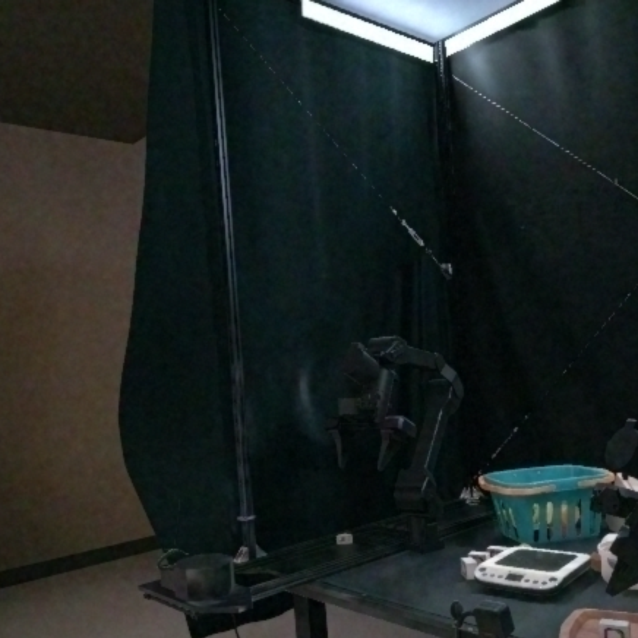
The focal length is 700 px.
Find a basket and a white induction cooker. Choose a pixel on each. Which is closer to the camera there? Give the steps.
Basket: at (524, 489), depth ≈ 142.5 cm
White induction cooker: at (505, 569), depth ≈ 120.1 cm
Compare the depths: 120.1 < 142.5
Closer: white induction cooker
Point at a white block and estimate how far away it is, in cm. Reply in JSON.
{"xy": [621, 631], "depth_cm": 91.8}
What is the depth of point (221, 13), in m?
1.54
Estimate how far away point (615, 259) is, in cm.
162.2
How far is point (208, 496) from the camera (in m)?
1.45
